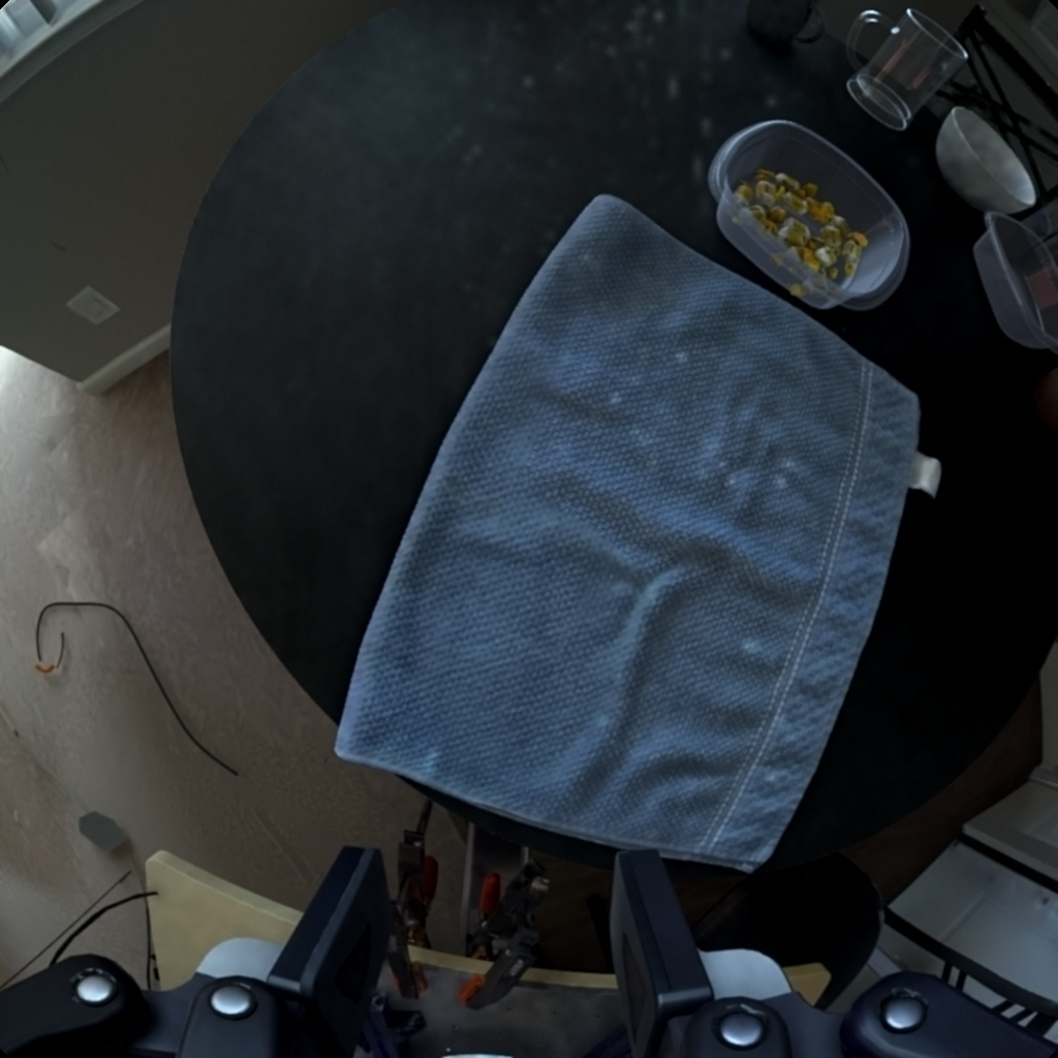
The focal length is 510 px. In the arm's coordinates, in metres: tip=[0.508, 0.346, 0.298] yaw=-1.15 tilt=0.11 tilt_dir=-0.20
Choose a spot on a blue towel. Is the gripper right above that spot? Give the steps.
Blue towel: at (614, 473)
Going straight down, the gripper lands at: (497, 665)
Gap right in the image: about 0.074 m
Gap up in the image: about 0.119 m
Image right, in the arm's axes = (cos(yaw), sin(yaw)) = (cos(-1.15), sin(-1.15)) = (0.408, -0.913)
Image up, in the arm's axes = (-sin(yaw), cos(yaw)) = (0.913, 0.408)
Move = gap right * image right + gap up * image up = 0.074 * (0.408, -0.913) + 0.119 * (0.913, 0.408) = (0.139, -0.019) m
Goal = tip + move = (0.508, 0.346) + (0.139, -0.019) = (0.647, 0.327) m
Length of the move = sqrt(0.139^2 + (-0.019)^2) = 0.140 m
Lined up (within 0.02 m)? 0.140 >= 0.02, so no
